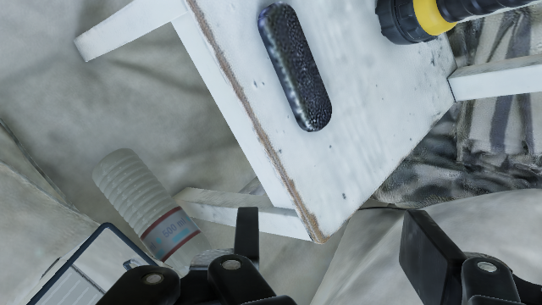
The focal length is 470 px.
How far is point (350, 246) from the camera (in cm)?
71.8
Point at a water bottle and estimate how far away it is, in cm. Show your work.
Position in the image: (170, 238)
Edges: (131, 227), (170, 195)
Size in the image = √((170 − 131)² + (227 − 195)²) = 50 px
Physical size ≈ 5.8 cm
Depth = focal length × physical size / size in the image = 470 × 5.8 / 50 = 54.5 cm
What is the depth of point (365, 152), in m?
0.46
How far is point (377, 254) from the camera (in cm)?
58.2
